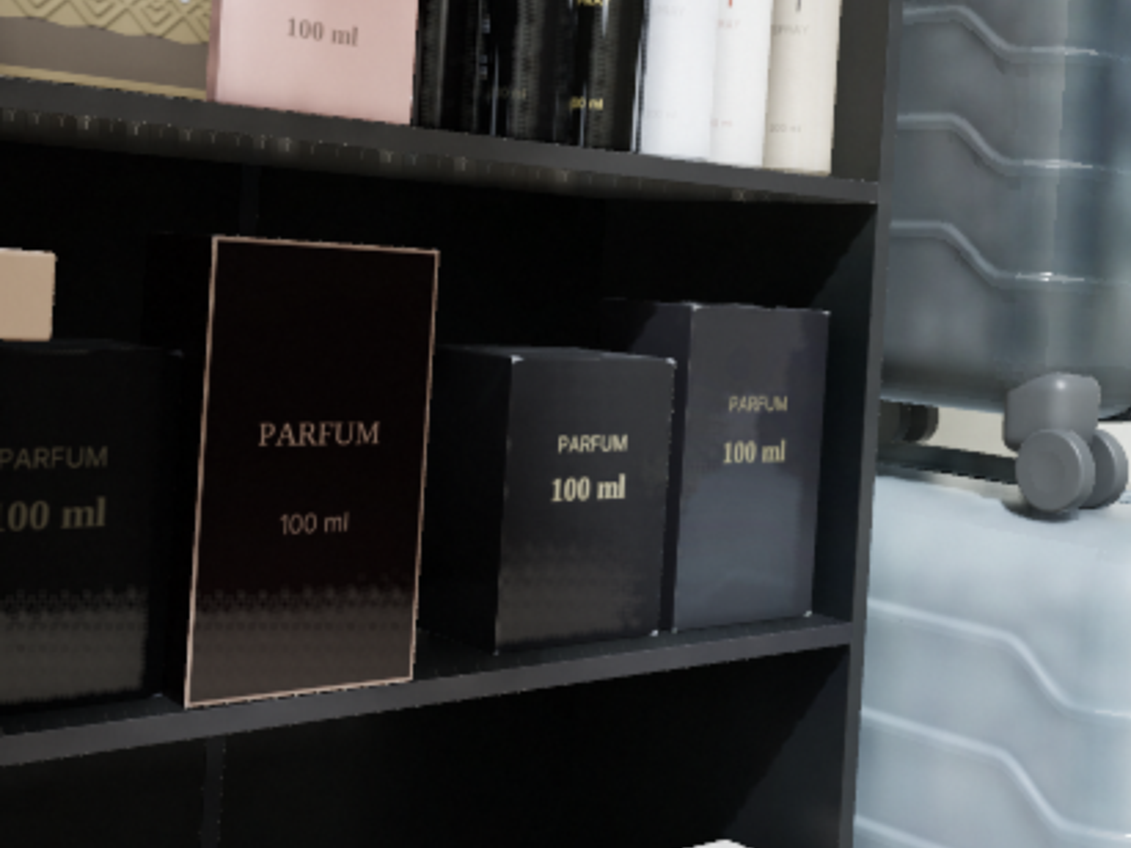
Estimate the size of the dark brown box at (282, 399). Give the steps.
Actual size ≈ 20.1 cm
Opposite edges: (264, 698), (293, 239)
Size in the image = sqrt((293 - 264)^2 + (698 - 239)^2) = 460 px
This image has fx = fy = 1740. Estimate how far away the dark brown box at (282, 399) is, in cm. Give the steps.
Depth = focal length * actual size / size in the image = 1740 * 20.1 / 460 = 76.0 cm
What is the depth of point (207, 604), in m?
0.74
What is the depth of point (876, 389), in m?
1.02
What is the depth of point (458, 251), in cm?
111.9
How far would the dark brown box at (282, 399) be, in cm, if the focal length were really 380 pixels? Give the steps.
Depth = focal length * actual size / size in the image = 380 * 20.1 / 460 = 16.6 cm
